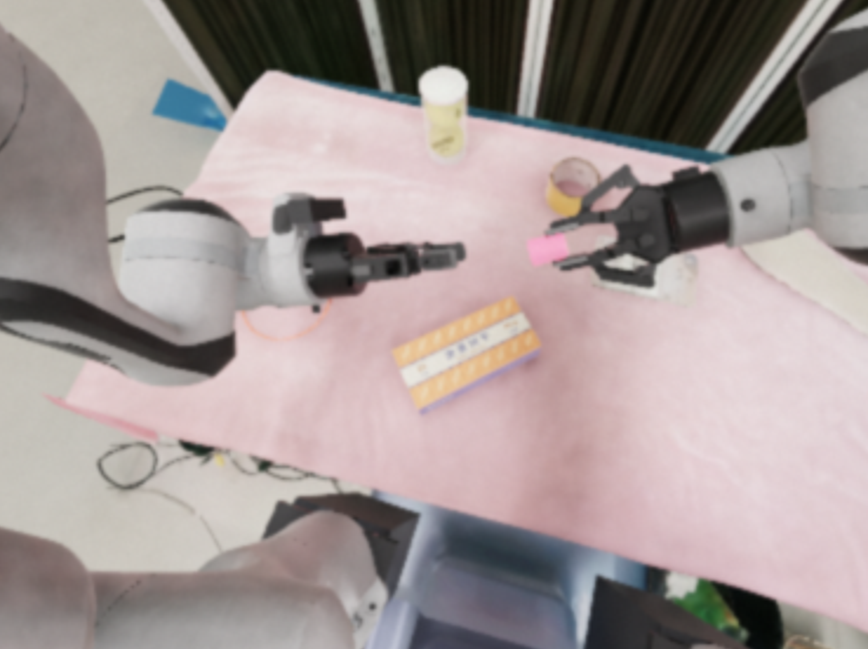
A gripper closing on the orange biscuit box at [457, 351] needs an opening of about 99 millimeters.
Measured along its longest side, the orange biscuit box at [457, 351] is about 197 millimeters.
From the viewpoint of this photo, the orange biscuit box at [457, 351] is 639 millimeters away.
